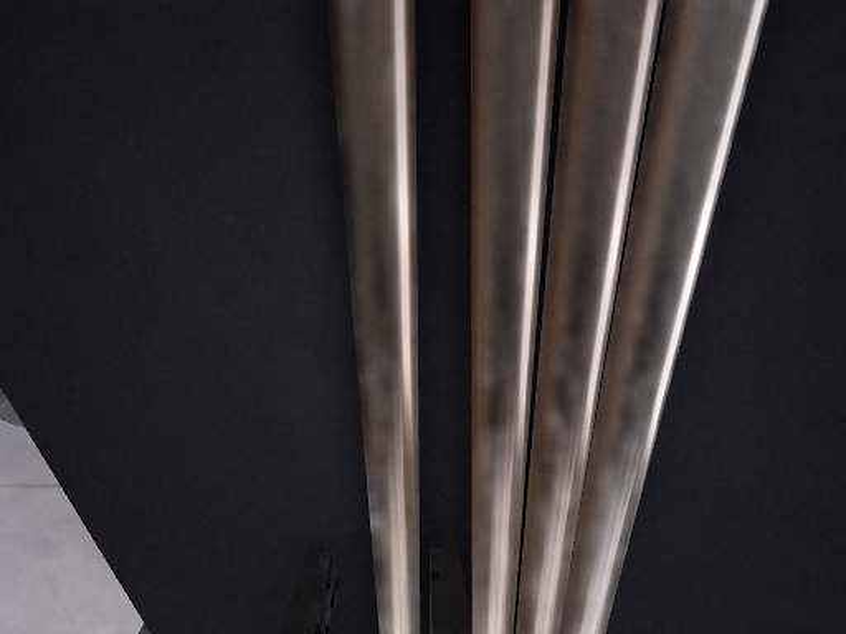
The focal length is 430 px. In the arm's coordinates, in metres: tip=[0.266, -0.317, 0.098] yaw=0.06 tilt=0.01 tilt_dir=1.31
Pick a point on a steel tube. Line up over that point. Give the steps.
Steel tube: at (559, 431)
Where the gripper would land: (386, 546)
Error right in the image ~ 0.041 m
Error up in the image ~ 0.040 m
Image right, in the arm's axes = (cos(yaw), sin(yaw)) = (cos(0.06), sin(0.06)) = (0.998, 0.060)
Image up, in the arm's axes = (-sin(yaw), cos(yaw)) = (-0.060, 0.998)
Move = error right * image right + error up * image up = 0.041 * (0.998, 0.060) + 0.040 * (-0.060, 0.998) = (0.039, 0.042) m
New position = tip + move = (0.266, -0.317) + (0.039, 0.042) = (0.305, -0.275) m
Distance to move = sqrt(0.039**2 + 0.042**2) = 0.057 m
Lined up already (within 0.02 m)? 0.057 >= 0.02, so no
